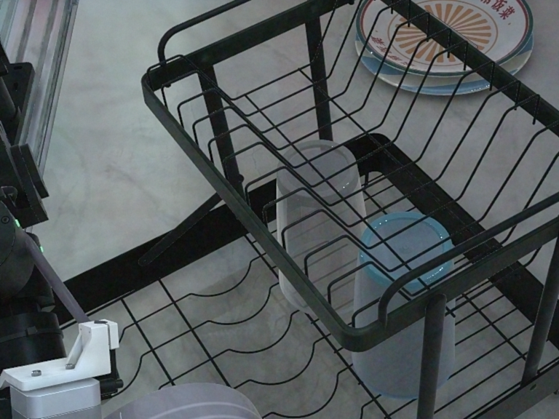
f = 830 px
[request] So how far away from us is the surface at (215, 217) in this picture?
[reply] 73.7 centimetres
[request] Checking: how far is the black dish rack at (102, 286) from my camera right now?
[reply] 71.8 centimetres
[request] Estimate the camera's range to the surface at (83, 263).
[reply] 80.3 centimetres
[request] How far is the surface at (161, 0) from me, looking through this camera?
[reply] 108.5 centimetres
